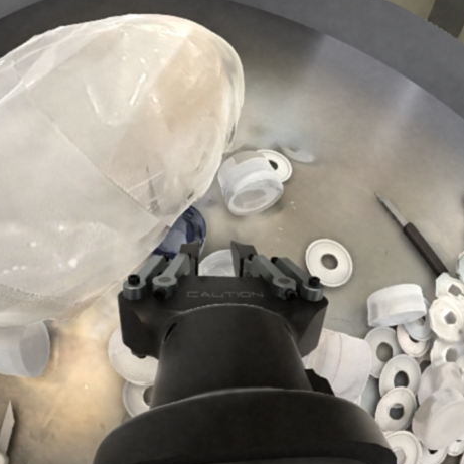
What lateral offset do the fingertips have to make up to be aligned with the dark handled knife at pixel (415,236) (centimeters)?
24.9 centimeters right.
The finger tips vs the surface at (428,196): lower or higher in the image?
Lower.
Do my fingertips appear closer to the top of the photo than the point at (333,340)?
Yes.
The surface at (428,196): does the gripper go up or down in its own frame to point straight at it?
Up.
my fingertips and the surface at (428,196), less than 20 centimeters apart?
No.
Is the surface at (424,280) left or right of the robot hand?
Right.
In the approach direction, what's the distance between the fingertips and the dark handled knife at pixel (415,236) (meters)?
0.055 meters.
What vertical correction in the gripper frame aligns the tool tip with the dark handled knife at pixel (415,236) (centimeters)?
1.3 centimeters down.
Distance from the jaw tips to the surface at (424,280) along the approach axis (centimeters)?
2.4 centimeters.
